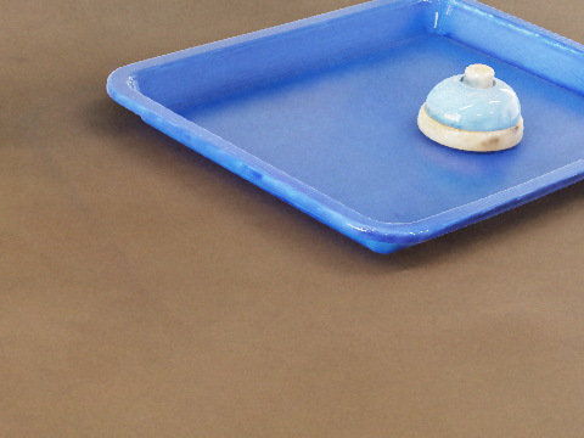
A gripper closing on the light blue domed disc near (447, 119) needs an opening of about 0.06 meters.
